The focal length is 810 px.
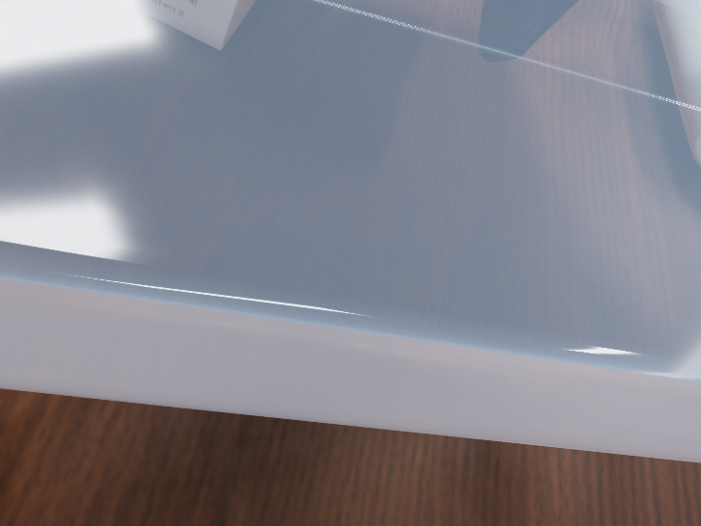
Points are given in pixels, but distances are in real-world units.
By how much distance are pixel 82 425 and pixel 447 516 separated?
67 millimetres

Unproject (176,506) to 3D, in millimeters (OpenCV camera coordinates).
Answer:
(-28, 39, 133)

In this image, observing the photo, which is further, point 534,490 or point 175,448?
point 534,490

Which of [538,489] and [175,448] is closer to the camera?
[175,448]

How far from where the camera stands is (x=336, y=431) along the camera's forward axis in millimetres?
153

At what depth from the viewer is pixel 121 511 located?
0.425 feet

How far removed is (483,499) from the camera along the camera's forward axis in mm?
156

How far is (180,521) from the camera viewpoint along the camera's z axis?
132 millimetres

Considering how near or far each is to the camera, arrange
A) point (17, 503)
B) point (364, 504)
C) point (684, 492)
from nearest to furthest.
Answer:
1. point (17, 503)
2. point (364, 504)
3. point (684, 492)

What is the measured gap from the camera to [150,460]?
0.446 ft

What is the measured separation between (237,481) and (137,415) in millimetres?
20

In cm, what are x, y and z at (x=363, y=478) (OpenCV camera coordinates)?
(0.2, 3.9, 14.9)

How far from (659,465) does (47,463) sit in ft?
0.410

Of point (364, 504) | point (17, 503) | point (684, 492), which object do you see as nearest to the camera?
point (17, 503)

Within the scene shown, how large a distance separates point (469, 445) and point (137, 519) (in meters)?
0.066

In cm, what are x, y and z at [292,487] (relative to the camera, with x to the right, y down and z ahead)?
(-1.0, 3.9, 14.3)

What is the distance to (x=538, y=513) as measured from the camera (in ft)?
0.520

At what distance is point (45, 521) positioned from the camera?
0.124 m

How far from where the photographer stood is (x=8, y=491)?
125 mm

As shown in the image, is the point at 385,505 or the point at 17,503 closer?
the point at 17,503

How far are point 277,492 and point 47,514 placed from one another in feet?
0.122

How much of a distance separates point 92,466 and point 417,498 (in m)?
0.058

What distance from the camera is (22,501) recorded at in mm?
125
